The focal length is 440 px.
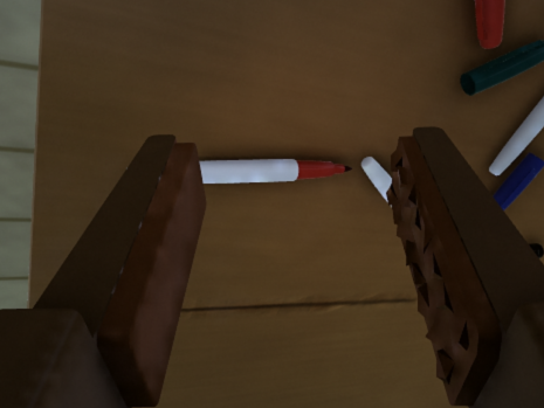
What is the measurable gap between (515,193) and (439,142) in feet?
0.93

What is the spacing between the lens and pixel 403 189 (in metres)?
0.06

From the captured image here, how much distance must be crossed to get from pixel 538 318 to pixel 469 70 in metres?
0.24

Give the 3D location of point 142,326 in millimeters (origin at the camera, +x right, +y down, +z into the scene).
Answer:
(-12, 12, 42)

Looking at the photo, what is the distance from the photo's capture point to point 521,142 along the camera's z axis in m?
0.28

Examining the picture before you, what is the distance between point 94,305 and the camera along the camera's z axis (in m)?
0.04

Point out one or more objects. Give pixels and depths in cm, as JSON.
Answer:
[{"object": "marker", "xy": [209, 168], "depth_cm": 21.8}, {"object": "red cap", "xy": [490, 30], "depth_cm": 22.2}, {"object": "blue cap", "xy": [520, 177], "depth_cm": 30.3}, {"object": "green cap", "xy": [484, 75], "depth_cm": 23.7}]

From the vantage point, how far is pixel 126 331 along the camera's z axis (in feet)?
0.13

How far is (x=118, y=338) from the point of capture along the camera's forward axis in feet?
0.13

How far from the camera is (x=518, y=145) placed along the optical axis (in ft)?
0.93

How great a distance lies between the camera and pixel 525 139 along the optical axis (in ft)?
0.92

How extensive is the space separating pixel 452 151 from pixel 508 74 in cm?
21.9

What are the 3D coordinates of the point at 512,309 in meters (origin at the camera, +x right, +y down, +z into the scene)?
(0.021, 0.009, 0.038)

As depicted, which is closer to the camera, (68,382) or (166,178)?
(68,382)

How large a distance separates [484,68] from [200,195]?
223mm

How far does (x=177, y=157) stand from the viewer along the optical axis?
6.2cm

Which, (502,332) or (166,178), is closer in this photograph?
(502,332)
